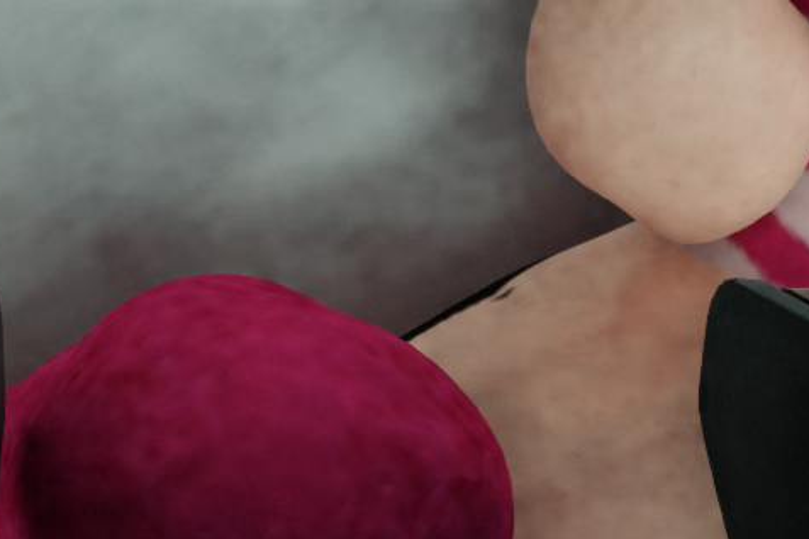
How far are the tips of the gripper jaws from the spot at <341, 66>?
[1] 13.7 inches
[2] 3.5 inches
[3] 5.6 inches
[4] 8.7 inches

[2]

does the tool need to go right to center on the spot at <669, 280>
[1] Yes
[2] No

[1]

Would you say the spot at <402, 261> is left or right of the gripper?
[1] right
[2] left

[1]

What is the vertical displacement of the spot at <669, 280> from the gripper axis in the tool frame? (in inches)

0.3 inches up

